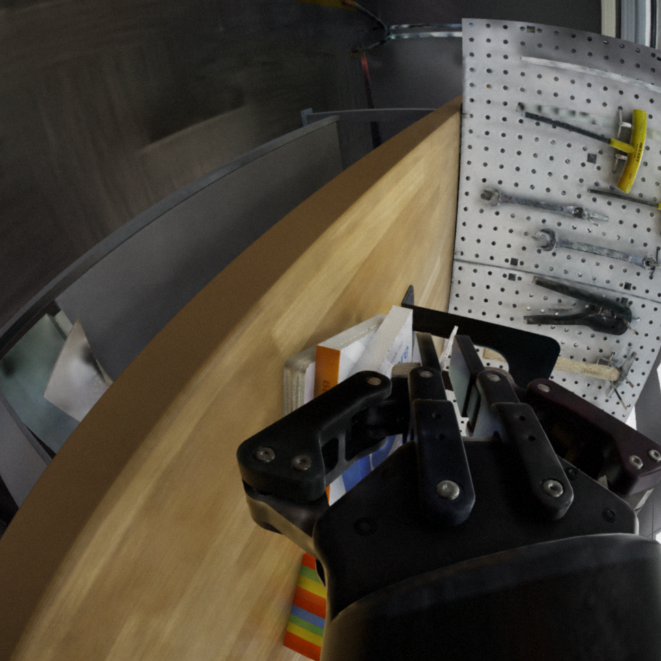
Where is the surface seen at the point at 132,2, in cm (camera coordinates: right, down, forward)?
(-51.1, -80.4, 53.7)

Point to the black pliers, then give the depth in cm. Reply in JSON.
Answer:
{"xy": [613, 323], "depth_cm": 45.5}

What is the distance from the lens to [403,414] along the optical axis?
0.125m

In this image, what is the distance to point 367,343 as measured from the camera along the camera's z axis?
0.637 ft

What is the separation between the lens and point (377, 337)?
0.198m

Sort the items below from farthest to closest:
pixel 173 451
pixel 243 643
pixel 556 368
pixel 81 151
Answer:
pixel 81 151 → pixel 556 368 → pixel 243 643 → pixel 173 451

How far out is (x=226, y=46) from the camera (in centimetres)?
85.4

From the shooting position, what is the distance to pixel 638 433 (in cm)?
8.2

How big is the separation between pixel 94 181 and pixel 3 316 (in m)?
0.357

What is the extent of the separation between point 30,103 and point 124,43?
0.282 m

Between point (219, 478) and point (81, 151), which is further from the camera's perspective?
point (81, 151)

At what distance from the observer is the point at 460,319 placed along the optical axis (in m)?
0.310

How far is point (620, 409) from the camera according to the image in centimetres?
52.1

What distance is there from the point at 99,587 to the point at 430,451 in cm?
11.7

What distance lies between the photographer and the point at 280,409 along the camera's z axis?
17.5 cm

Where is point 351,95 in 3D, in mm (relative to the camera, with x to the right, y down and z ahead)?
(82, -1209, 1589)

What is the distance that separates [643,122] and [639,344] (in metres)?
0.367

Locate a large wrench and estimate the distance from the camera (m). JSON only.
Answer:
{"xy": [551, 238], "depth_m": 0.451}

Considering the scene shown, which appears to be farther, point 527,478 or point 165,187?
point 165,187
